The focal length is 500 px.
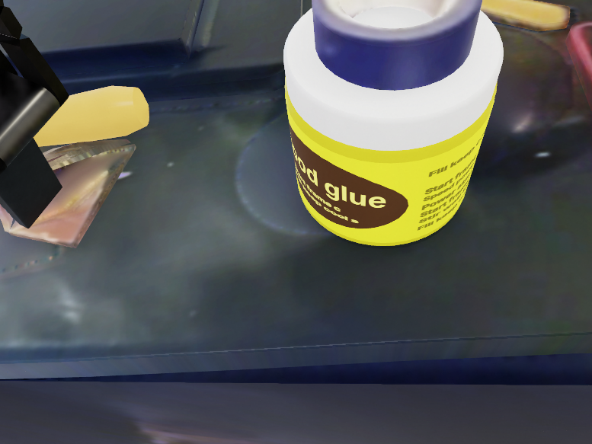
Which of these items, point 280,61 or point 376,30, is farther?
point 280,61

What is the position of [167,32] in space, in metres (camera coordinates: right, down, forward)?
(-0.071, -0.105, 0.277)

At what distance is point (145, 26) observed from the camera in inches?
11.12

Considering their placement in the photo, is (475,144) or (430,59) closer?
(430,59)

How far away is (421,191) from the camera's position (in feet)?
0.61

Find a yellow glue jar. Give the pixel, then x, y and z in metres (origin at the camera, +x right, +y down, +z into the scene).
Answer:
[409, 188], at (0.041, -0.012, 0.183)

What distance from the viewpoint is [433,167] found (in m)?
0.18

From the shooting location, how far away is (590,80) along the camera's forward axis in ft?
0.83

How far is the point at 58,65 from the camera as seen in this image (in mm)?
285

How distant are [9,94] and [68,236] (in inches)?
3.78

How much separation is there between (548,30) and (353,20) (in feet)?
0.60

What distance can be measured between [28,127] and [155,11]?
0.17 meters

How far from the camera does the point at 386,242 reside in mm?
213

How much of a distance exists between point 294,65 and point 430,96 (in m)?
0.05

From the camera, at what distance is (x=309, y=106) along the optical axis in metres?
0.17

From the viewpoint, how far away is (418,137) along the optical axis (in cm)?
16.2

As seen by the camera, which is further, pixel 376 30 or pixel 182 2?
pixel 182 2

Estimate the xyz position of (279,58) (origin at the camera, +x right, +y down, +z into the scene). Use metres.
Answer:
(-0.009, -0.091, 0.279)
